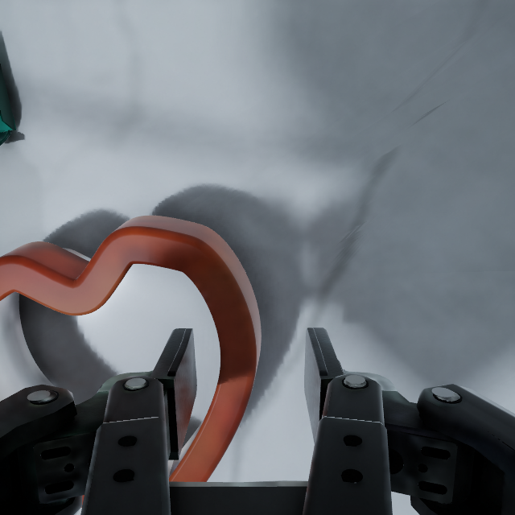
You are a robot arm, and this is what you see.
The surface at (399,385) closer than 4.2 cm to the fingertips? Nope
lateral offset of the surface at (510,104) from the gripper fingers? Right by 9.2 cm
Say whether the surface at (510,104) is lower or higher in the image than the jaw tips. Higher
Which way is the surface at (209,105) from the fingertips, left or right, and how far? Left by 1.5 cm
